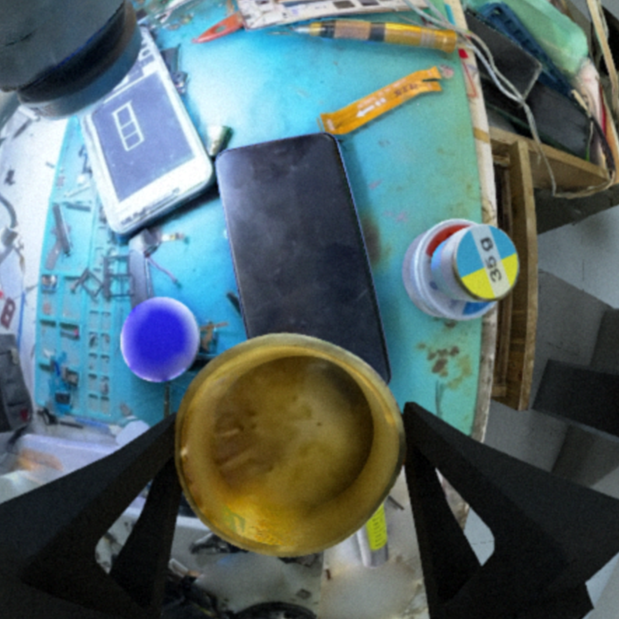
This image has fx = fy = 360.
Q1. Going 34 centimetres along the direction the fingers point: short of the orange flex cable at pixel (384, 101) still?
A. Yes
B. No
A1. B

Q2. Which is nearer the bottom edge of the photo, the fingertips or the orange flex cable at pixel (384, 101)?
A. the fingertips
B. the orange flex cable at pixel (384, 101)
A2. A

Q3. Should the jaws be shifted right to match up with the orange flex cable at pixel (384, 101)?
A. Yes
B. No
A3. A

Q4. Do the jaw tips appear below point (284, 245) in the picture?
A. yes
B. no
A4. A

